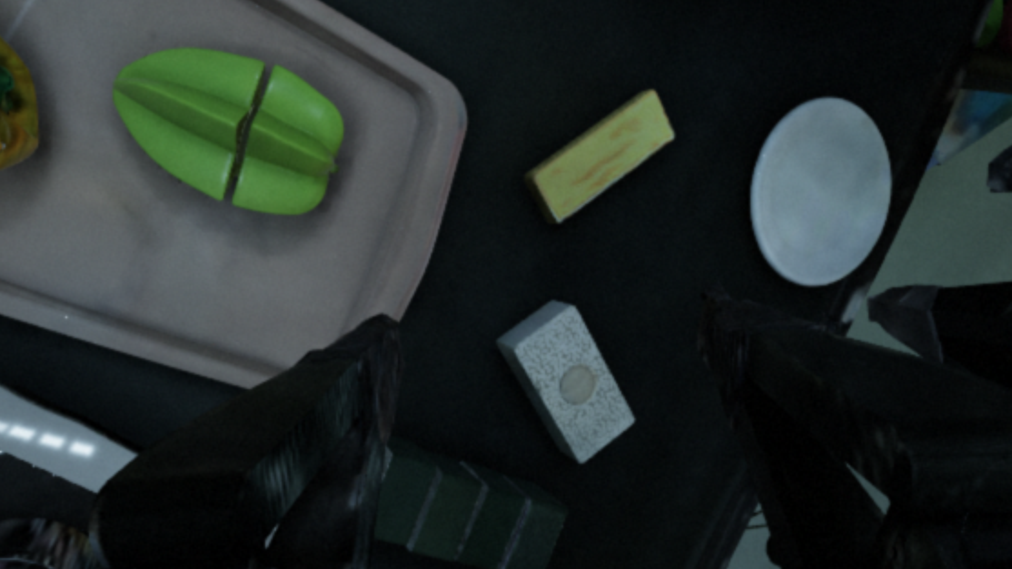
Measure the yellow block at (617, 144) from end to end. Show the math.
Physical size ≈ 7.7 cm
Opposite edges: (536, 203), (664, 111)
Size in the image = √((664 − 536)² + (203 − 111)²) = 158 px
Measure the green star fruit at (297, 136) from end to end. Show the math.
Physical size ≈ 4.6 cm
Opposite edges: (278, 214), (310, 87)
Size in the image = √((310 − 278)² + (214 − 87)²) = 131 px
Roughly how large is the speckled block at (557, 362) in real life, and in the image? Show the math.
Physical size ≈ 7.4 cm
Opposite edges: (530, 316), (606, 444)
Size in the image = √((606 − 530)² + (444 − 316)²) = 149 px
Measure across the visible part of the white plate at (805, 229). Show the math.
Physical size ≈ 9.9 cm
Opposite edges: (821, 98), (821, 285)
Size in the image = 285 − 98 = 187 px
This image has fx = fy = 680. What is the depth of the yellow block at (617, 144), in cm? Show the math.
Depth = focal length × physical size ÷ size in the image = 680 × 7.7 ÷ 158 = 33.1 cm
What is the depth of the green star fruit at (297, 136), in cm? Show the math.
Depth = focal length × physical size ÷ size in the image = 680 × 4.6 ÷ 131 = 23.9 cm
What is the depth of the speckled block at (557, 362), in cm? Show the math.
Depth = focal length × physical size ÷ size in the image = 680 × 7.4 ÷ 149 = 33.8 cm
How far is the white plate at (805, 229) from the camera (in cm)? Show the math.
Depth = focal length × physical size ÷ size in the image = 680 × 9.9 ÷ 187 = 36.0 cm
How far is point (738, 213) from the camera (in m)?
0.366
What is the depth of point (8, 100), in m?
0.217
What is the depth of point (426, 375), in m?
0.317
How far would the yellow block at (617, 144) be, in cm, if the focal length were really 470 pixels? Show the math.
Depth = focal length × physical size ÷ size in the image = 470 × 7.7 ÷ 158 = 22.9 cm
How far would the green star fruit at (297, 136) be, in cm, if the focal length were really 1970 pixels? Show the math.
Depth = focal length × physical size ÷ size in the image = 1970 × 4.6 ÷ 131 = 69.2 cm
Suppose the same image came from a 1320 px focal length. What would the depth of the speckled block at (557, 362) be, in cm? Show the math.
Depth = focal length × physical size ÷ size in the image = 1320 × 7.4 ÷ 149 = 65.6 cm
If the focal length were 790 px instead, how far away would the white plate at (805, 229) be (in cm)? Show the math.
Depth = focal length × physical size ÷ size in the image = 790 × 9.9 ÷ 187 = 41.8 cm
